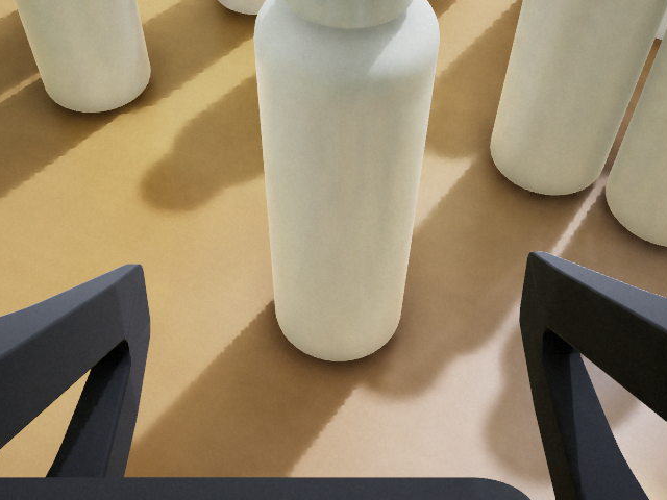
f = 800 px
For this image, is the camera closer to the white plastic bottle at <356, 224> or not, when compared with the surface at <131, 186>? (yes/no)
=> Yes
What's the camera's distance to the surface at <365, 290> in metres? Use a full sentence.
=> From the viewpoint of this photo, the surface at <365, 290> is 0.197 metres away.
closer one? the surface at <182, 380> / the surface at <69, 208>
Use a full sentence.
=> Looking at the surface at <182, 380> and the surface at <69, 208>, the camera sits closer to the surface at <182, 380>.
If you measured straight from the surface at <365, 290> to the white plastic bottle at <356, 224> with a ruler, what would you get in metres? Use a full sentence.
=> The surface at <365, 290> and the white plastic bottle at <356, 224> are 0.026 metres apart.
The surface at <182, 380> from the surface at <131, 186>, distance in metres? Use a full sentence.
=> Going straight from the surface at <182, 380> to the surface at <131, 186> covers 0.076 metres.
